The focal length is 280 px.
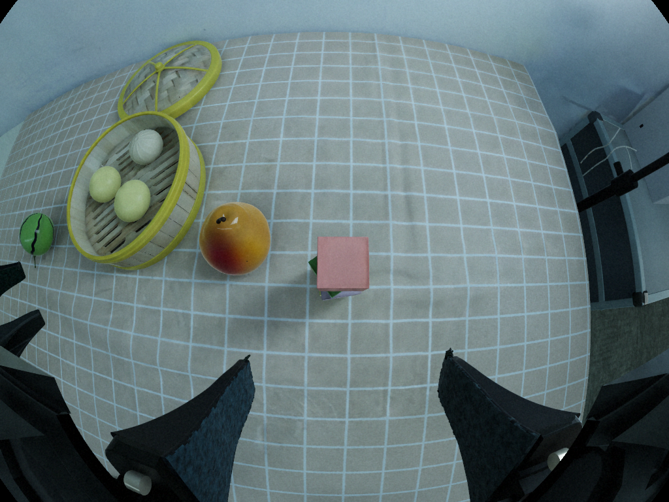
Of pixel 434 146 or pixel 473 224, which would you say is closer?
pixel 473 224

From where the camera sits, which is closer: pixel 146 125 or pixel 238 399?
pixel 238 399

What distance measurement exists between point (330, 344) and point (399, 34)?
1.784 ft

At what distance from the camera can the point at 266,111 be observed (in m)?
0.36

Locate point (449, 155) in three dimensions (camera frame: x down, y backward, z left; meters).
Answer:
(-0.134, -0.352, -0.161)

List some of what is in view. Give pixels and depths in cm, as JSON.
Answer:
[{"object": "pink cube", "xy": [349, 264], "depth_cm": 17.9}, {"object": "orange fruit", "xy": [236, 235], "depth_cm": 24.5}, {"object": "steamer lid", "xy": [166, 85], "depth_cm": 35.0}, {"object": "white bun", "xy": [149, 149], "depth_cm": 29.7}, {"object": "green watermelon", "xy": [38, 237], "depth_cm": 27.3}]

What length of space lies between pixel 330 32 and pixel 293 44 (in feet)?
0.25

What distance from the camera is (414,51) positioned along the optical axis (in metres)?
0.40

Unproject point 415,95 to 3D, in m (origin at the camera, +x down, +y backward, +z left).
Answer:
(-0.243, -0.375, -0.127)

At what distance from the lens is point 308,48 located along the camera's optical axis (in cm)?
39.8

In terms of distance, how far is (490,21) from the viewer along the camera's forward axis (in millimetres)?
335

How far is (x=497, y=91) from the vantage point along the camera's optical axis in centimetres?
38.5

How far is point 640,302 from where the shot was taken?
1.137 ft

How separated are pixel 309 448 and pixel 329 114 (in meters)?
0.44

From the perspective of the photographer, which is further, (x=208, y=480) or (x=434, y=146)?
(x=434, y=146)

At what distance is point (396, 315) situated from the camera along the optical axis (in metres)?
0.31

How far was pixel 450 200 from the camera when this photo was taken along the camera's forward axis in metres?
0.34

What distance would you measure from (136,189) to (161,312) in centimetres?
15.9
